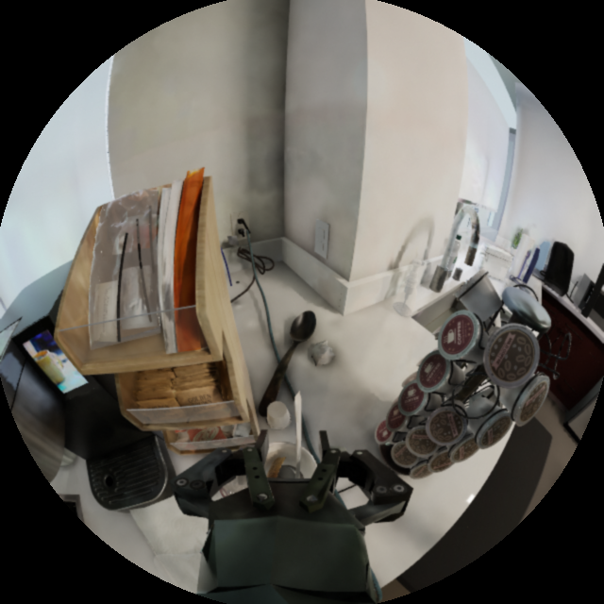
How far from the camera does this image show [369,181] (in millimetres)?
444

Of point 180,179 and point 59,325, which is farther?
point 180,179

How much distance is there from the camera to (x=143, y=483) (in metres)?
0.193

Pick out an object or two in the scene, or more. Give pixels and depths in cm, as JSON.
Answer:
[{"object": "wooden condiment organizer", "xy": [209, 321], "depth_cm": 14.5}, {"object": "clear pump bottle", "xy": [408, 301], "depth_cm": 60.5}, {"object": "coffee maker drip tray", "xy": [139, 472], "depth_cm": 20.6}, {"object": "long thin white strip", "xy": [298, 417], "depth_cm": 21.5}]

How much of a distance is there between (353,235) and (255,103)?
0.612 m

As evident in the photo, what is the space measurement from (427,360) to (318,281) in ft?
1.705

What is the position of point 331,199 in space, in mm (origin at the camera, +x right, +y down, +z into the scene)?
(84, -288, 552)

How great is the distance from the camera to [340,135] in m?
0.428

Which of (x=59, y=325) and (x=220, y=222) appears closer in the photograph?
(x=59, y=325)

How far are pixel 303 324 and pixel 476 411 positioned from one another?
469 mm

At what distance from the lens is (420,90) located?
0.327 m

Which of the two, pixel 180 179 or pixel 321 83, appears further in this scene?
pixel 321 83

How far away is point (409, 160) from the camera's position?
460 millimetres

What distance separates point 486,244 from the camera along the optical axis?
899mm

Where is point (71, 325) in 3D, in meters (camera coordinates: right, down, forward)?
(-0.226, 0.023, 0.121)

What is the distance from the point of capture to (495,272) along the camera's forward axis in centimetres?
91.3

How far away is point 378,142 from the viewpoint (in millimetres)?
391

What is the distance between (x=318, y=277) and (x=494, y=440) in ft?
2.079
